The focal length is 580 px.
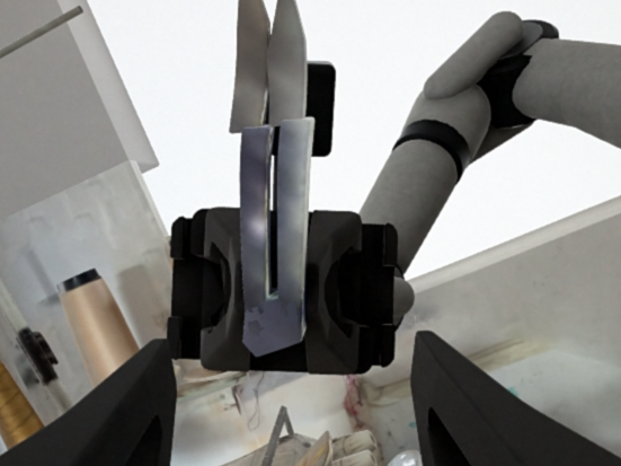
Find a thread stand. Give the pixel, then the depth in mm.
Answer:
(40,360), 718 mm

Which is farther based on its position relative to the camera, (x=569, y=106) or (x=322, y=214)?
(x=569, y=106)

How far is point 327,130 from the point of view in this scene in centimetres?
27.4

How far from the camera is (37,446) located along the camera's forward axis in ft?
0.225

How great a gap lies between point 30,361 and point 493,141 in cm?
60.8

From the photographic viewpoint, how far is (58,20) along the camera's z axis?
64.8cm

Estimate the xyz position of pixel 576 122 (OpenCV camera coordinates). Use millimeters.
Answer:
(214, -88, 487)

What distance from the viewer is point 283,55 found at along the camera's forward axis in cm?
14.9

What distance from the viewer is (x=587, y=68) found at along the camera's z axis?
0.468 m

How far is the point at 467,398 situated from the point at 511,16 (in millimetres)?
513

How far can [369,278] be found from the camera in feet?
0.877

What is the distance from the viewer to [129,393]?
84 millimetres

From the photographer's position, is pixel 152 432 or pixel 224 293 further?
pixel 224 293

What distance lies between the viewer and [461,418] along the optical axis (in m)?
0.083

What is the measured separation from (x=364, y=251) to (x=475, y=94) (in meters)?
0.307

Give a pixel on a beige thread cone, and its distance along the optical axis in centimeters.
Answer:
[83,300], 67.9 centimeters

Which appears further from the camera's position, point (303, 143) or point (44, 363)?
point (44, 363)

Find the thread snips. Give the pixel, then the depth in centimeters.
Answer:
[280, 63], 15.0 centimeters

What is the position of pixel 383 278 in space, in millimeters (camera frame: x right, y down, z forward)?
(33, 21, 268)

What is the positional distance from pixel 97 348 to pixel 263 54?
61.0 cm
